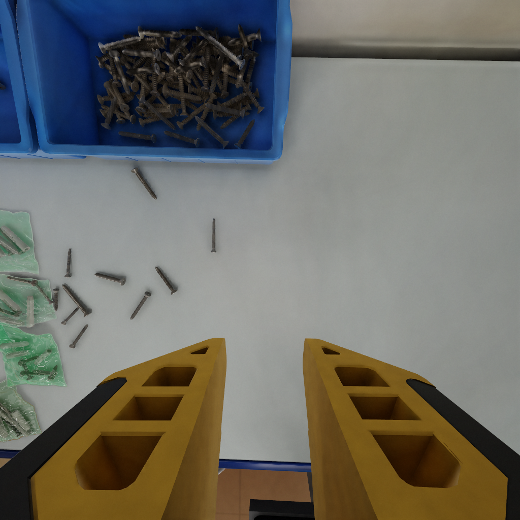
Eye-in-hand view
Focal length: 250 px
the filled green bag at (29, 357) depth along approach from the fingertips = 11 centimeters
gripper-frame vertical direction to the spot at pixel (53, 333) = down
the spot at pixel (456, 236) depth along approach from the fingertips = 14 centimeters
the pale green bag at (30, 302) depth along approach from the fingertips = 12 centimeters
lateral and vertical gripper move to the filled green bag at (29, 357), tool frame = left by 23 centimeters, down by 13 centimeters
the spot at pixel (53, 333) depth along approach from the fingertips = 12 centimeters
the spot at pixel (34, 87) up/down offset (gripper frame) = up by 9 centimeters
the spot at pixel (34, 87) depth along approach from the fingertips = 11 centimeters
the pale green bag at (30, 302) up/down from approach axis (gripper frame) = down by 7 centimeters
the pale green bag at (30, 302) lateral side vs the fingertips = left
